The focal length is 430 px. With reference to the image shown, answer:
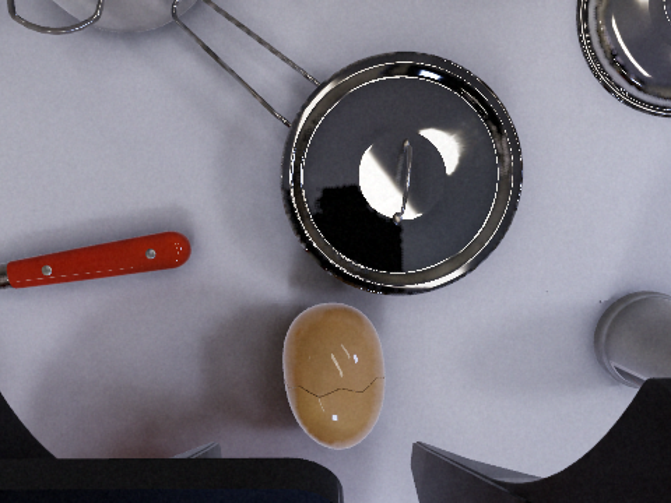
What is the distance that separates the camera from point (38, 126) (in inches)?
7.89

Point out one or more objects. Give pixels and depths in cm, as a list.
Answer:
- lid [385, 136]: 17.8 cm
- light brown egg [337, 410]: 17.1 cm
- fork [41, 270]: 19.3 cm

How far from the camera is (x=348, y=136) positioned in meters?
0.179

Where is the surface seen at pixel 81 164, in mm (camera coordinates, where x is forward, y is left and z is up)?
(203, 123, 42)

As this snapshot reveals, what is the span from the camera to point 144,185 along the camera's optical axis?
20.5cm

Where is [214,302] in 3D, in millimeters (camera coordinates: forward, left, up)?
(211, 60, -25)

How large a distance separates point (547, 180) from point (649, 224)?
0.172 ft

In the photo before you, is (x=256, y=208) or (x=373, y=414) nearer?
(x=373, y=414)

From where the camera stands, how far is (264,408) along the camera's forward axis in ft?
0.709

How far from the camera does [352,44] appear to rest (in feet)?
0.665

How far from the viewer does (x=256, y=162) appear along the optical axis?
20.6 centimetres

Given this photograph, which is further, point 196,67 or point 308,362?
point 196,67

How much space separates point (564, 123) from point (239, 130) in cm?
15.2

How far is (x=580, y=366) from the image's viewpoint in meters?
0.220

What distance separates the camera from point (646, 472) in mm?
52

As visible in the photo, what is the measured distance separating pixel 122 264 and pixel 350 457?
146 millimetres

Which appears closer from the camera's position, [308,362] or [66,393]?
[308,362]

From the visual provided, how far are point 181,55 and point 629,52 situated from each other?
0.661 feet
